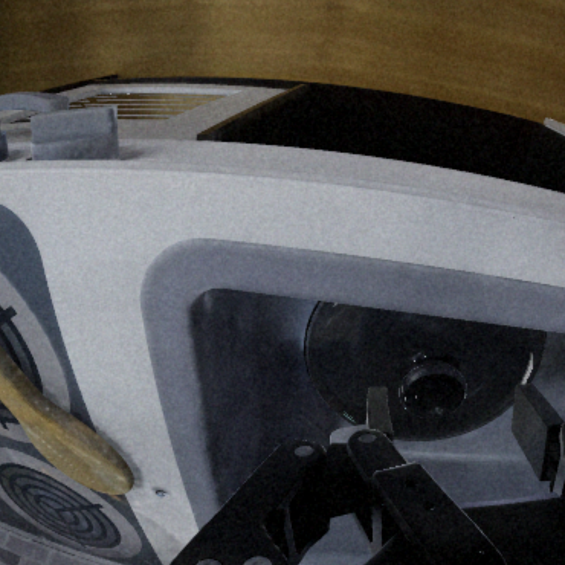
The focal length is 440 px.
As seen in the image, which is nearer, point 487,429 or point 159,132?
point 487,429

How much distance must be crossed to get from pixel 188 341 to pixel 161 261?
0.092ft

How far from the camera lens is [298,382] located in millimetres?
232

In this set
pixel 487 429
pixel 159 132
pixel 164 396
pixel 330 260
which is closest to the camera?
pixel 330 260

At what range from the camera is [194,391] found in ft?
0.480

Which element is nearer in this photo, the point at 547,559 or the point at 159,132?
the point at 547,559

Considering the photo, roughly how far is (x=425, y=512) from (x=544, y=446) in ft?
0.218

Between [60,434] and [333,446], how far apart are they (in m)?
0.118

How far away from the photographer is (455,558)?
0.196 feet

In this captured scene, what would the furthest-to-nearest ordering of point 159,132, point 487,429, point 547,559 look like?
point 159,132 → point 487,429 → point 547,559

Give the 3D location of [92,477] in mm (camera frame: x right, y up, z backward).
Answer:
(-93, -87, -181)

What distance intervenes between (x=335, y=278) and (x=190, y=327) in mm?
49

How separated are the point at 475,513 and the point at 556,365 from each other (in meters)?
0.161

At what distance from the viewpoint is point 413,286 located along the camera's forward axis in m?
0.112

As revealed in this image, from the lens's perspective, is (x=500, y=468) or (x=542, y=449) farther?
(x=500, y=468)

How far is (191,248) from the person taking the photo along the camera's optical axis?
118 mm

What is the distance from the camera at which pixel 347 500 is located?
110mm

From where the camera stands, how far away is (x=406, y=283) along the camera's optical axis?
0.367 ft

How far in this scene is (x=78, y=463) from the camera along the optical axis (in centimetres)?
17.5

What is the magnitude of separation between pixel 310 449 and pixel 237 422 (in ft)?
0.308

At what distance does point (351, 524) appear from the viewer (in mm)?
213

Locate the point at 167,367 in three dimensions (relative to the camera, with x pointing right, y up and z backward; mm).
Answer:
(-39, -27, -142)

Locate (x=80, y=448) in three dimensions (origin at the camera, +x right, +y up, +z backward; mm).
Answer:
(-89, -67, -166)
